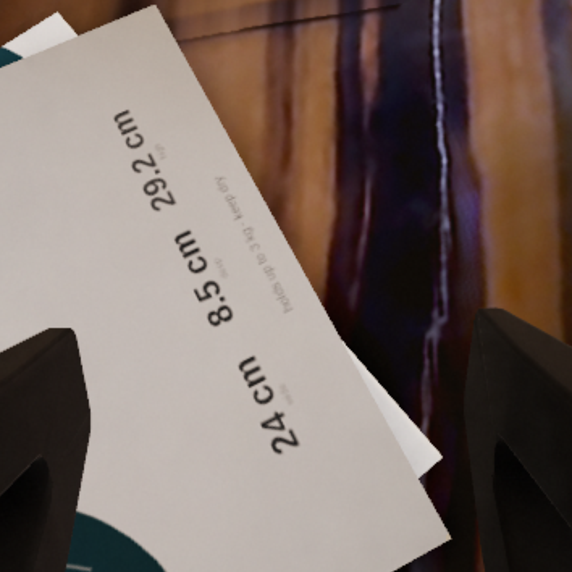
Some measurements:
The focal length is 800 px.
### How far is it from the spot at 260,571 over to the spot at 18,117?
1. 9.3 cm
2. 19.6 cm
2

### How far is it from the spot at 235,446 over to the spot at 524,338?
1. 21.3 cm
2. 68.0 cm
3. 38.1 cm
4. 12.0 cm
1

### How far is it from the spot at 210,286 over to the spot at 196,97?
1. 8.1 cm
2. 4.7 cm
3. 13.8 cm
1

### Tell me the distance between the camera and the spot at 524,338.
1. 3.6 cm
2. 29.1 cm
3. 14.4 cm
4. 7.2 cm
4

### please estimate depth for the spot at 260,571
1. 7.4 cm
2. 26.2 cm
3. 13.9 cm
2

